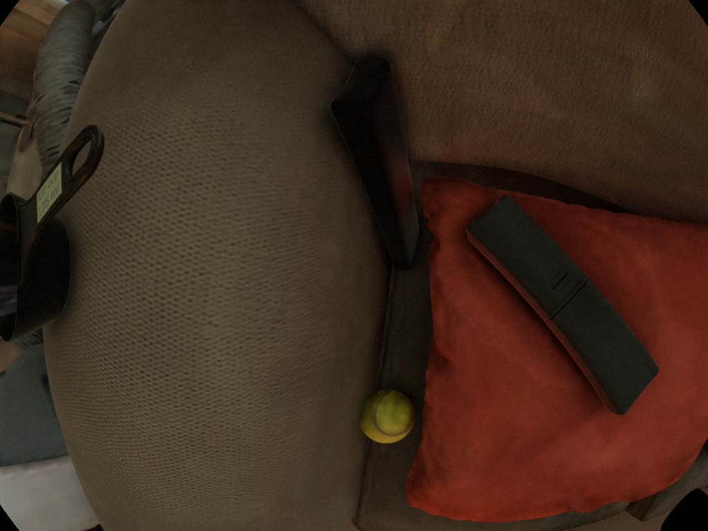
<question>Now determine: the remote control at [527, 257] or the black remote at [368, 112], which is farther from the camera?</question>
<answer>the remote control</answer>
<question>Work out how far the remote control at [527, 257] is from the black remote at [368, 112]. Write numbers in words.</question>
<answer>six inches</answer>
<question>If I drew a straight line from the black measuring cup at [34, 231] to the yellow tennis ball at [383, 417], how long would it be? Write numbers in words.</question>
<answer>thirteen inches</answer>
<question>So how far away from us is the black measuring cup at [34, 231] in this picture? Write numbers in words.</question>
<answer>three inches</answer>
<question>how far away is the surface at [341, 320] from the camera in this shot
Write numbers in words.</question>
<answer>eight inches</answer>
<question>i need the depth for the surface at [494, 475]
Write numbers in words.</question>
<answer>seven inches</answer>
